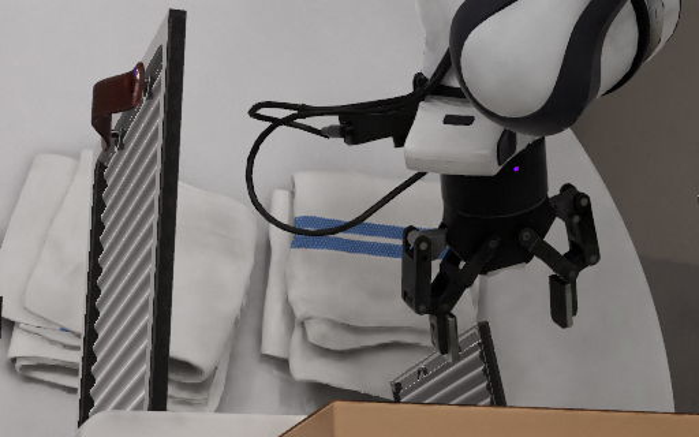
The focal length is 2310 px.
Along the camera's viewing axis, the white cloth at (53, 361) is 1.74m out.
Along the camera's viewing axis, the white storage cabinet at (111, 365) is 1.10m out.
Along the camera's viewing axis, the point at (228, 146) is 1.85m out.
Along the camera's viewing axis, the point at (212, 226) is 1.78m out.
